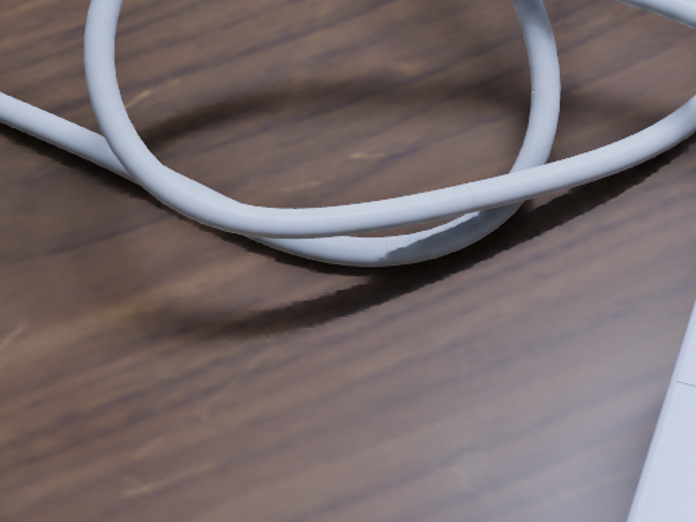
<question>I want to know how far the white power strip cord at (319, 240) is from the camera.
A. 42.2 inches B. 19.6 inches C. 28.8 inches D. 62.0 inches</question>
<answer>B</answer>
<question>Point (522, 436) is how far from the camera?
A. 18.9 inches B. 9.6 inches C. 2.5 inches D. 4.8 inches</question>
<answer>A</answer>
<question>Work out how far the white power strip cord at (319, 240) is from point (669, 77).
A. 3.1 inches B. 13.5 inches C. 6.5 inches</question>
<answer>A</answer>
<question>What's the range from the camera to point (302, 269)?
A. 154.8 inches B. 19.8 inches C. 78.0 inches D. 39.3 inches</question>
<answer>B</answer>
